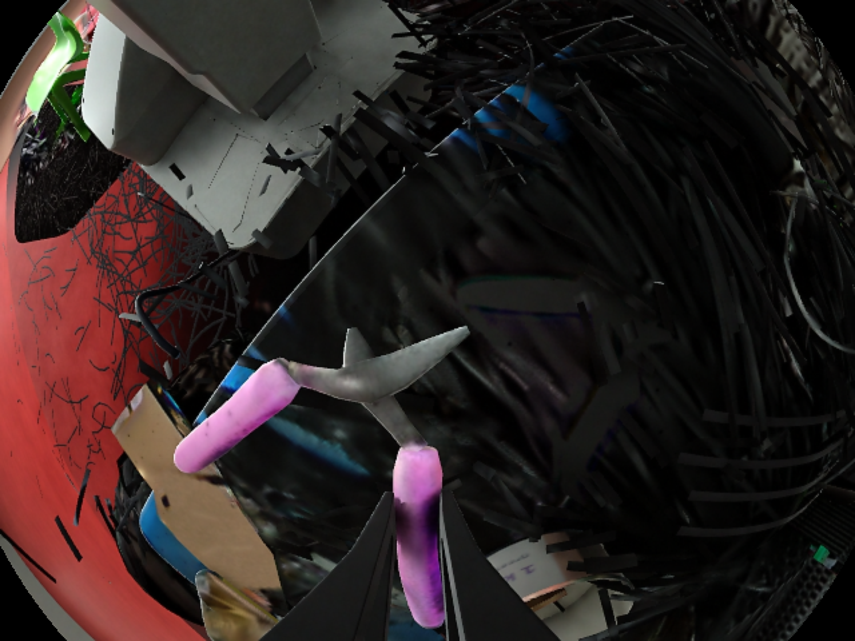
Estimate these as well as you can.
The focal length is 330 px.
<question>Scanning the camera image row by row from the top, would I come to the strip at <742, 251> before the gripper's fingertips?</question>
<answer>Yes.</answer>
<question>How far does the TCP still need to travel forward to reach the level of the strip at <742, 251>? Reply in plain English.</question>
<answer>The gripper's remaining advance to be level with the strip at <742, 251> is 9.5 centimetres.</answer>
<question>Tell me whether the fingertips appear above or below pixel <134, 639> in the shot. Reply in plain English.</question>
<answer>In the shot, the fingertips are above pixel <134, 639>.</answer>
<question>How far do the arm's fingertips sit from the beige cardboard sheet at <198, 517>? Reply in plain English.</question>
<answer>The distance from the fingertips to the beige cardboard sheet is 24.6 centimetres.</answer>
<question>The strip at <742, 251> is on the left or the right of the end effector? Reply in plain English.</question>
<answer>For alignment with the strip at <742, 251>, the direction of travel is right.</answer>
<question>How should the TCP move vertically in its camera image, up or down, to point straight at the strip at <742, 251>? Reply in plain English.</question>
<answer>As shown by the wrist cam, the gripper reaches the strip at <742, 251> in aim by moving up.</answer>
